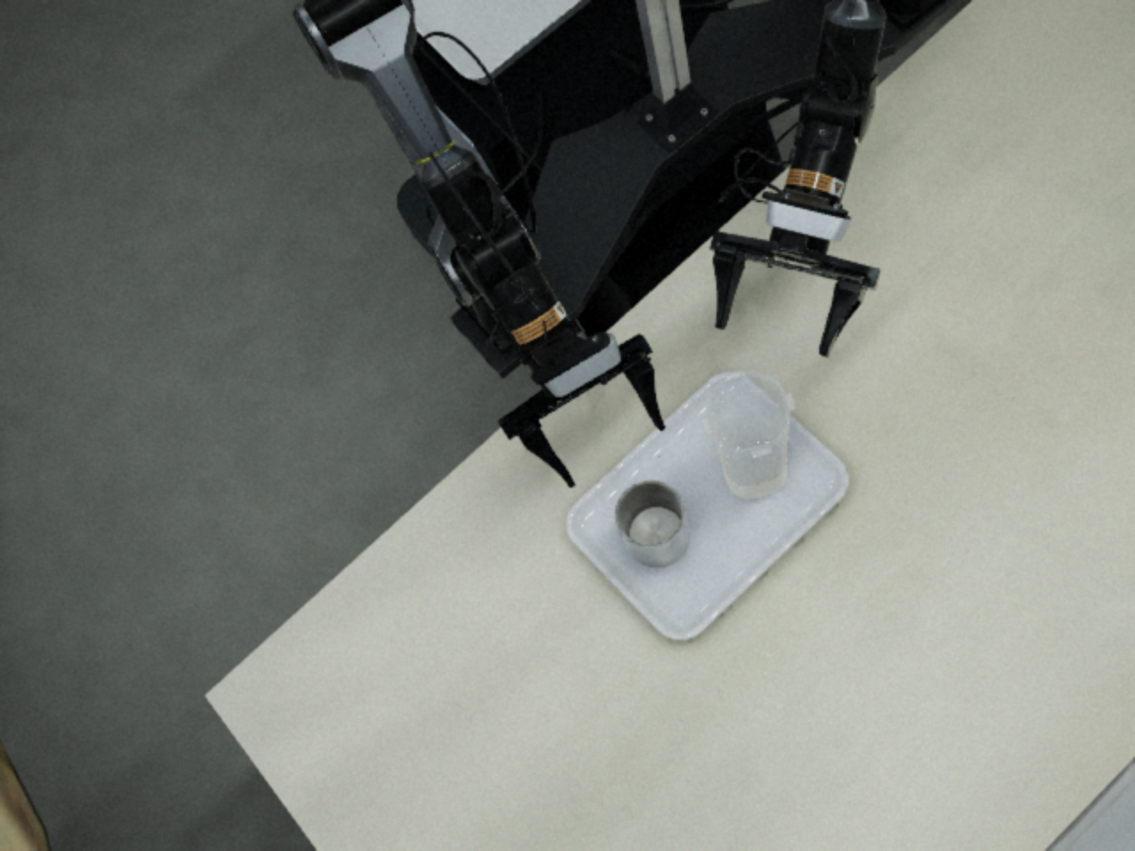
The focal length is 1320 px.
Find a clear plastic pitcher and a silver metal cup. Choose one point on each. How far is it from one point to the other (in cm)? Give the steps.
Clear plastic pitcher: at (759, 422), depth ≈ 137.2 cm
Silver metal cup: at (665, 530), depth ≈ 138.8 cm
Difference in the image plane ≈ 14.9 cm
Depth difference = 138.8 - 137.2 = 1.6 cm
Straight-line distance = √(difference in the image plane² + depth difference²) = √(14.9² + 1.6²) = 15.0 cm
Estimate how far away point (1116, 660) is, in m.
1.28
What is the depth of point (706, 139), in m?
1.55
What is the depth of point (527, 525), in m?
1.43
